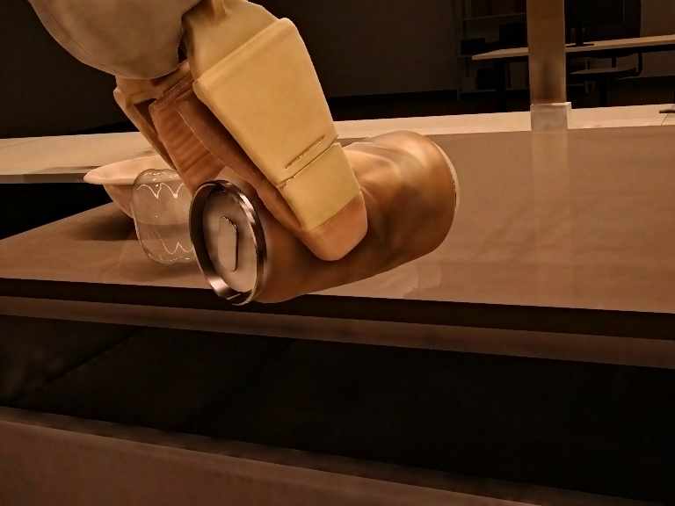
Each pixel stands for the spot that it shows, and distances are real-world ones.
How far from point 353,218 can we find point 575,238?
0.239 metres

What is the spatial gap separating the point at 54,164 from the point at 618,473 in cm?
185.5

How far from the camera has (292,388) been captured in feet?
2.957

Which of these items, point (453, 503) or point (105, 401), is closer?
point (453, 503)

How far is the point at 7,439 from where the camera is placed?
0.608 metres

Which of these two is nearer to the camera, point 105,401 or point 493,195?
point 493,195

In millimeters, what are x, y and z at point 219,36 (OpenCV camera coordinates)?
(-42, -77, 290)

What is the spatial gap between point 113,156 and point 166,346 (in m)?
1.520

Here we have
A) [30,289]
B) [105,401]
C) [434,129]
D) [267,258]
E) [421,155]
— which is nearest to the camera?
[267,258]

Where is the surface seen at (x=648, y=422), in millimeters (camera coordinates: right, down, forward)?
(285, 155, 751)

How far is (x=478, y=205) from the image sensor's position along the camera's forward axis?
2.106 ft

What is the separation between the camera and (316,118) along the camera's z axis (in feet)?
1.025

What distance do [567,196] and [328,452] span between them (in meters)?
0.318

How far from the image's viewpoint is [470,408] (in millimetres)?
814

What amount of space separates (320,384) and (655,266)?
51.2cm

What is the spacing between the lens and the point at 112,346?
31.49 inches

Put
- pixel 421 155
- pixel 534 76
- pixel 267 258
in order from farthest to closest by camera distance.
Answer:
pixel 534 76
pixel 421 155
pixel 267 258

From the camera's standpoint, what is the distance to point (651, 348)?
0.406 m

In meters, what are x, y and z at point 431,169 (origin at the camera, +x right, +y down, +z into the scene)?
(0.044, -0.038, 0.378)

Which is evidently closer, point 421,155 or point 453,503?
point 421,155

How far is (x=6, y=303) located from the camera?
23.64 inches

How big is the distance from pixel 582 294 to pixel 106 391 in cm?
47.1

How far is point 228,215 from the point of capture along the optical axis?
34.6 centimetres
